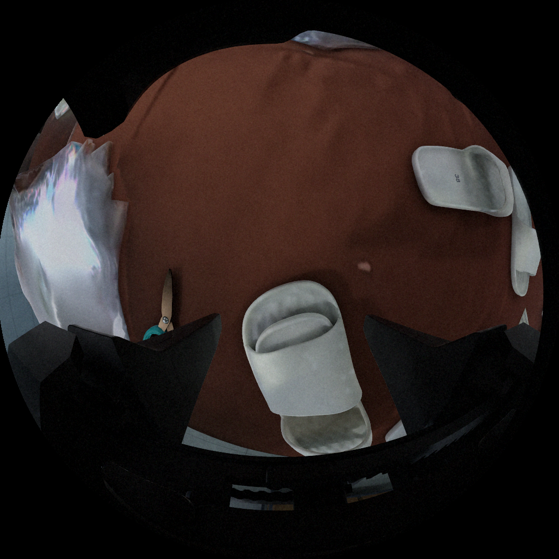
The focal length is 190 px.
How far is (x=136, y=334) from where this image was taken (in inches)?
8.03

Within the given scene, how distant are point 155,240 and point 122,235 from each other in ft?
0.181

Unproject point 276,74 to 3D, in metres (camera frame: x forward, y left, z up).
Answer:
(0.143, 0.004, 0.250)

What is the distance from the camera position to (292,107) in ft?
0.499

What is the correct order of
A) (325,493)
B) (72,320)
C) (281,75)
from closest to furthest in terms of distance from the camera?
(325,493)
(281,75)
(72,320)

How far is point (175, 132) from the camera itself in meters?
0.161

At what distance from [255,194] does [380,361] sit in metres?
0.168

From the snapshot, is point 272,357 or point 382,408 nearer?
point 272,357

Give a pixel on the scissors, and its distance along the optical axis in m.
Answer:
(167, 323), 0.189 m

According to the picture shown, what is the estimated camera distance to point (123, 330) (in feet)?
0.652

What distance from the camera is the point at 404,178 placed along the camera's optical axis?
15.8 centimetres

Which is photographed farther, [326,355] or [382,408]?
[382,408]

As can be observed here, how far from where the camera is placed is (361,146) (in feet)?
0.512

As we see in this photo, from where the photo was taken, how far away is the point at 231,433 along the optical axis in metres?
0.223

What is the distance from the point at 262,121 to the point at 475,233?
0.297 meters

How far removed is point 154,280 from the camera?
0.190 metres

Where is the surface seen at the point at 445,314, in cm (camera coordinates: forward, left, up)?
(17.9, -20.7, -4.4)

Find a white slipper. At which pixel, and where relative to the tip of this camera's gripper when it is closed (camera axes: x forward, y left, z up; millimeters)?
(463, 180), offset (32, -220, 148)

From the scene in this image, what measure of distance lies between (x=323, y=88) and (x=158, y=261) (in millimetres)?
279
